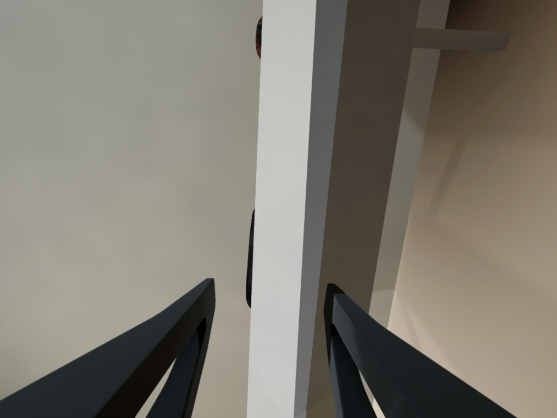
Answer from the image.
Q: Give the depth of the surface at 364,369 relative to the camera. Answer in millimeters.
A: 67 mm
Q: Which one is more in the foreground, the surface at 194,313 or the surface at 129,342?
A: the surface at 129,342
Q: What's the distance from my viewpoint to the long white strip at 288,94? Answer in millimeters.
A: 90 mm
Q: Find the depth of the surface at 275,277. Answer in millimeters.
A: 95 mm
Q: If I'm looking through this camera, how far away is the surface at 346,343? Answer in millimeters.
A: 81 mm
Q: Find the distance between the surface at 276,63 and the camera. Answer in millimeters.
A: 89 mm
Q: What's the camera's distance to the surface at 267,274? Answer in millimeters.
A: 95 mm
